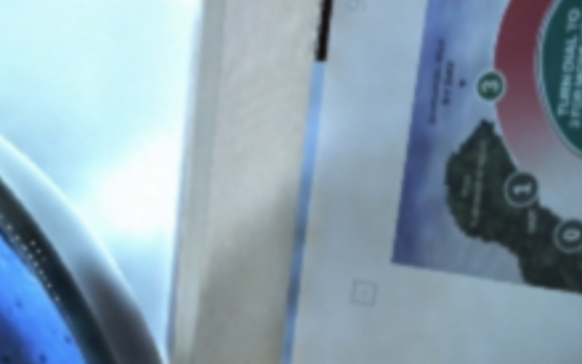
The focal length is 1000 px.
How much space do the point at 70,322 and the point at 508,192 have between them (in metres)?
0.23

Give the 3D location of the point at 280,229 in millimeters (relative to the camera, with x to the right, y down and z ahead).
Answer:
(-4, 18, 363)

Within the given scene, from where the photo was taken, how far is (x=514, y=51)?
0.35 meters

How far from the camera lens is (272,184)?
34.4cm

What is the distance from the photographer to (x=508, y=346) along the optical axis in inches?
14.46

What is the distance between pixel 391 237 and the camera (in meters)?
0.37

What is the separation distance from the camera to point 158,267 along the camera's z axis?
0.22m

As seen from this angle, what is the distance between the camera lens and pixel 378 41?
36.6cm

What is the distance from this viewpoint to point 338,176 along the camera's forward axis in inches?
14.81

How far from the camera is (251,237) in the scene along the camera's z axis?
1.074 ft

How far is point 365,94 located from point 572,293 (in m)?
0.10

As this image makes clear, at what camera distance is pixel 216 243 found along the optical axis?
0.960 ft

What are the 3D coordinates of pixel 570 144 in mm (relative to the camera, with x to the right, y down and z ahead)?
(96, -12, 352)

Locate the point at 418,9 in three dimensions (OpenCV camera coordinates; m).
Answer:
(0.045, -0.060, 0.361)

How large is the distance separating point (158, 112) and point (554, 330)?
0.672ft
